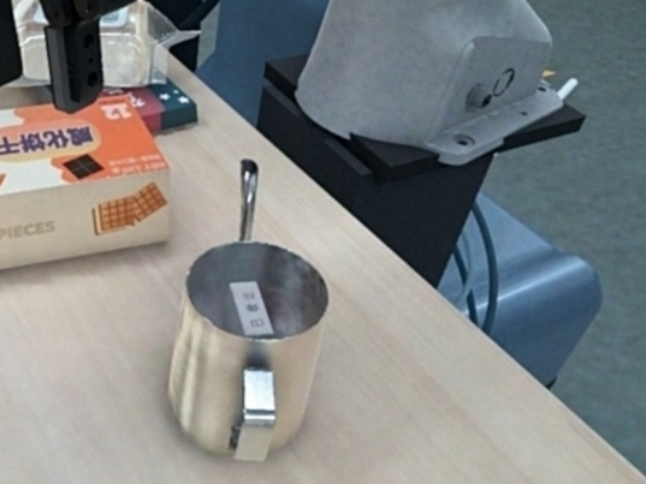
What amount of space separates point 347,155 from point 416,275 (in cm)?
13.6

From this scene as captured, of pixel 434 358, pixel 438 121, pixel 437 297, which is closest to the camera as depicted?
pixel 434 358

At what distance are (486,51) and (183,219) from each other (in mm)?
248

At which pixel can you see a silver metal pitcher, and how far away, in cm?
(231, 412), 31.4 cm

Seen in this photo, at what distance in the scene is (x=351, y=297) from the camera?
1.442 feet

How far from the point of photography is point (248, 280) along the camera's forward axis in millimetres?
351

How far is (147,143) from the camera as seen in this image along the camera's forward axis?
1.393 ft

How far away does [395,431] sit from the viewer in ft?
1.212

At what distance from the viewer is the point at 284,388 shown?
0.312 meters

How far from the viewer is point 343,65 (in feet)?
1.804

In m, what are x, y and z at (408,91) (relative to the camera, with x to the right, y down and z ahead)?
(0.057, -0.106, 0.541)

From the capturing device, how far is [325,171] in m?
0.582

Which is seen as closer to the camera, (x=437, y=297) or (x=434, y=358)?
(x=434, y=358)

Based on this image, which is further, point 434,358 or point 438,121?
point 438,121

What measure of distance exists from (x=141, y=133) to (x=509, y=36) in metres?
0.282

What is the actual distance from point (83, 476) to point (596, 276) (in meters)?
0.915

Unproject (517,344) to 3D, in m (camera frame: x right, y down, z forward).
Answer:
(0.248, 0.135, 1.008)

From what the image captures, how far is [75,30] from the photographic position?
0.273 metres
